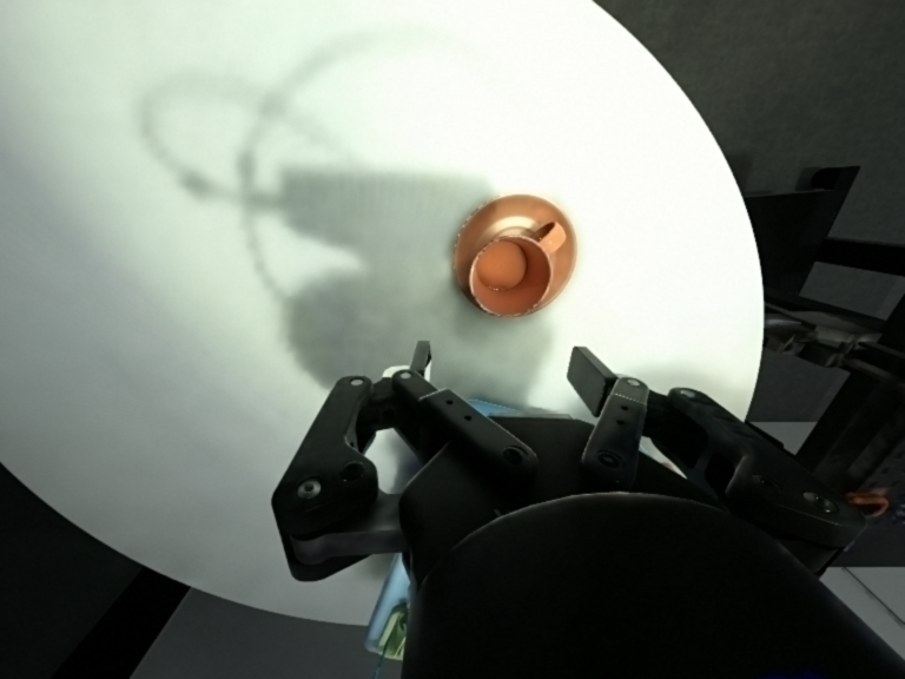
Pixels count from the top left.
### Which one's nearer to the gripper jaws — the surface at x=557, y=90 or the orange cup?
The orange cup

### In the wrist-mounted camera's frame, is an up or a down shift needed to point at the surface at x=672, y=116?
Up

### what's the side-to-side gap from the fingers to the surface at x=543, y=371
In inches, please. Roughly is fine. Write numbers in words.
Three inches right

### Looking down the gripper's axis, how far ahead of the tips is the surface at x=672, y=116? In inches, please. Roughly is fine. Write numbers in words.
Four inches

### Give me the range from the camera to the surface at x=543, y=371. In inches, please. Roughly is fine. Write numbers in words.
Twelve inches

